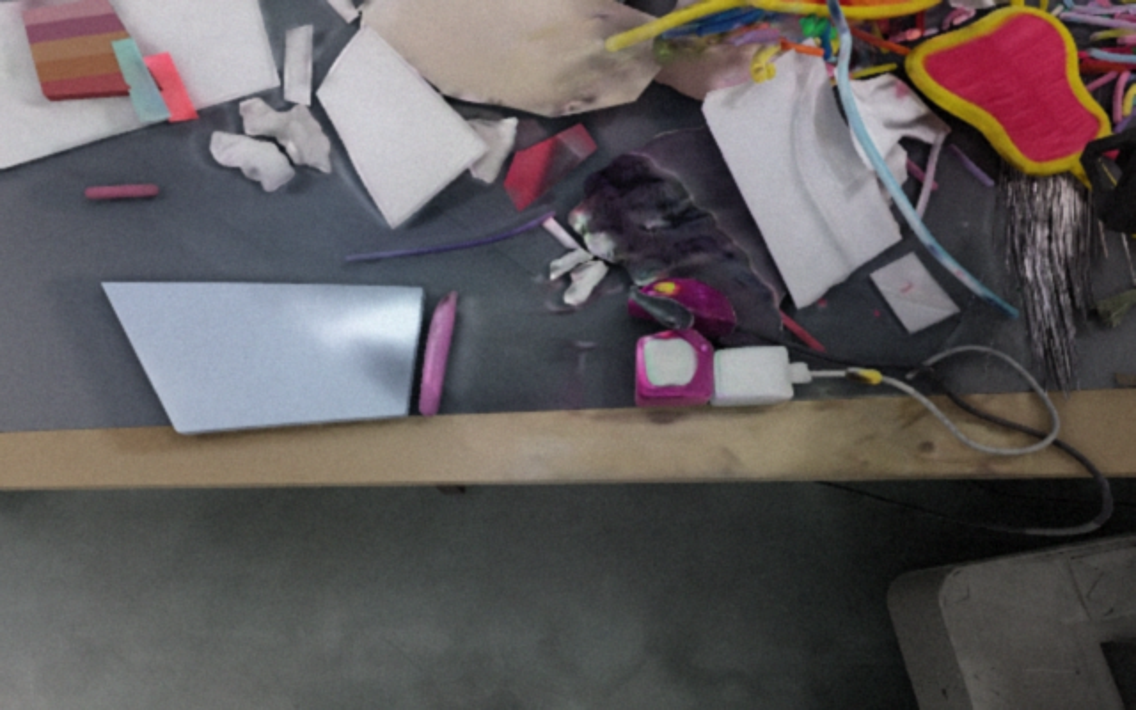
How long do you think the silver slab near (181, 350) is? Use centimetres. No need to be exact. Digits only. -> 23
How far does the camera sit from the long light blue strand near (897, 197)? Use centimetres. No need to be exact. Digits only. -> 53
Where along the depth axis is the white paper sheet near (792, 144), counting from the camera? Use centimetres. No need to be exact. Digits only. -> 55
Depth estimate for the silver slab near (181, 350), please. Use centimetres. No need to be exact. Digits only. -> 58
